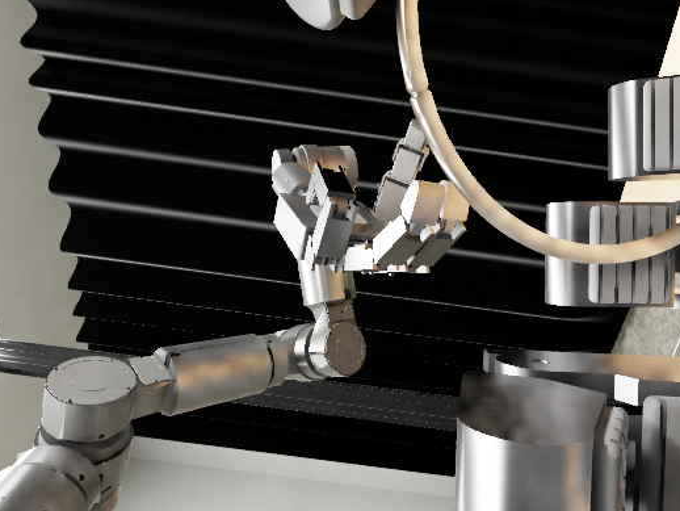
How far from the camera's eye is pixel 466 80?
1.314m

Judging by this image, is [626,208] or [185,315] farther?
[185,315]

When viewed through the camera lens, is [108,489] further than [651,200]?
Yes

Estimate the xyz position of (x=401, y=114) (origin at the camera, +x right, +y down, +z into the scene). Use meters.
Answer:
(0.170, -0.386, 1.365)

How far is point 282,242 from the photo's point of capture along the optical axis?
5.256 ft

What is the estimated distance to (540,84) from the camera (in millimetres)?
1305

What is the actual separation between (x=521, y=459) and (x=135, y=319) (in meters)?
1.811

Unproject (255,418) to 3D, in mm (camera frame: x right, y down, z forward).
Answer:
(-303, 589, 1815)

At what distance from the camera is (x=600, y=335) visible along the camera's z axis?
163.3cm

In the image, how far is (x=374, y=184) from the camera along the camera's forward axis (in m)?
1.416

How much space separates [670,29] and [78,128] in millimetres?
1571

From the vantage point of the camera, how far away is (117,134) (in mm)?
1414

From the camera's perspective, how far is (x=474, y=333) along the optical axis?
1.610 metres

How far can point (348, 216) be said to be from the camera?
1.394ft

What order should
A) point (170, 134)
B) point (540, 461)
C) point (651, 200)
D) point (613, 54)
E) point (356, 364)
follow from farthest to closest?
point (170, 134) > point (613, 54) > point (356, 364) > point (651, 200) > point (540, 461)

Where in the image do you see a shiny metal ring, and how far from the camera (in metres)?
[533, 239], 0.093 metres

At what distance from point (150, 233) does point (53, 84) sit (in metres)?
0.479
